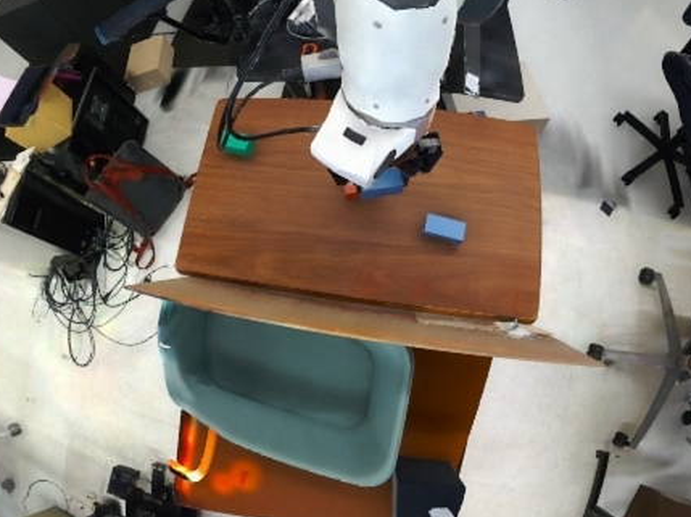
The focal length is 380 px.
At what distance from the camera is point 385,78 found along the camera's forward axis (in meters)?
0.25

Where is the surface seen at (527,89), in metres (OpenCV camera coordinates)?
(0.737, -0.647, 1.304)

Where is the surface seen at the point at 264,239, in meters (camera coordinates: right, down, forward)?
(-0.127, -0.031, 0.596)

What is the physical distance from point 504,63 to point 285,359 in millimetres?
740

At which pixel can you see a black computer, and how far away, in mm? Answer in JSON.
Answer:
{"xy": [37, 210], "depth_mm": 1040}

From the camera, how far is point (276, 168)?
621mm

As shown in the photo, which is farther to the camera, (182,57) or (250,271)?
(182,57)

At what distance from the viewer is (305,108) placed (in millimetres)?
642

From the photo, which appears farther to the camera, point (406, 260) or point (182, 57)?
point (182, 57)

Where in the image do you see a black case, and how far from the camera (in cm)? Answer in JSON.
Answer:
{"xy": [421, 512], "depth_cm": 49.1}

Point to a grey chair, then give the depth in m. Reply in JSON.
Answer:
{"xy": [680, 358], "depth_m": 1.001}

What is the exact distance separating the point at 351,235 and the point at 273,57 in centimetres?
44.5

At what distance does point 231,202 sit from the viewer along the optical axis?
2.015 ft

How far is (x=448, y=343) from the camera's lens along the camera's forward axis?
0.41 m

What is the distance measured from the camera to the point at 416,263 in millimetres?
573

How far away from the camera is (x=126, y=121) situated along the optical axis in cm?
136.4

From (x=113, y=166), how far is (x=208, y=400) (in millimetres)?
1001

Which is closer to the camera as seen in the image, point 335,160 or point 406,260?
point 335,160

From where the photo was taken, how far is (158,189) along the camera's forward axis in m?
1.33

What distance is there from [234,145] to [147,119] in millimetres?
1220

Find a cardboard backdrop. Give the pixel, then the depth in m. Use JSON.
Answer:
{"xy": [247, 306], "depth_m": 0.464}
